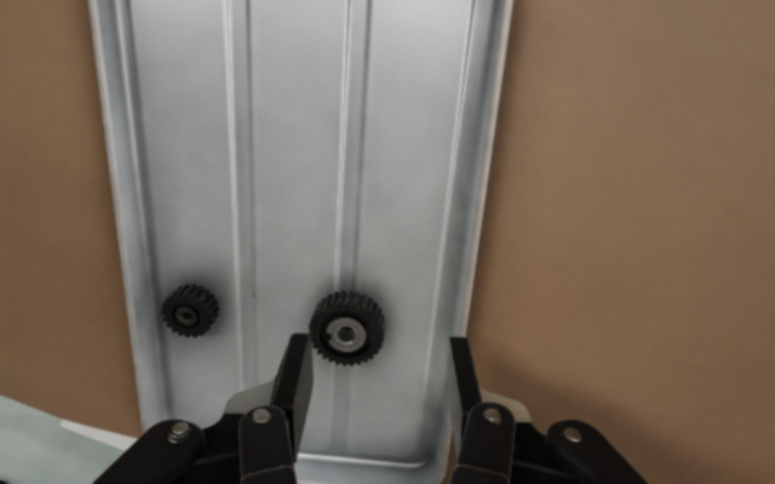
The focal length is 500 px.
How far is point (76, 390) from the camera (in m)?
0.250
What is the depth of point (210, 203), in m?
0.205
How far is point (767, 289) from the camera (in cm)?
21.1
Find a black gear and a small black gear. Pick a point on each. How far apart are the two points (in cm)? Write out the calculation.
Black gear: at (361, 349), depth ~ 21.8 cm
Small black gear: at (197, 303), depth ~ 21.2 cm
Offset in the image plane ~ 7.2 cm
Depth offset = 21.8 - 21.2 = 0.6 cm
Total distance = sqrt(offset in the image plane**2 + depth offset**2) = sqrt(7.2**2 + 0.6**2) = 7.2 cm
